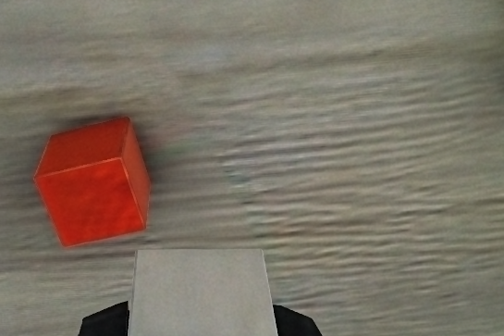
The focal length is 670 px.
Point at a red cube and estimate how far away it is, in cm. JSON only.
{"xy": [89, 180], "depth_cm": 21.0}
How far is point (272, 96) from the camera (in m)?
0.23
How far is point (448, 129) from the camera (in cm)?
23.3
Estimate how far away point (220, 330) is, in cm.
12.9
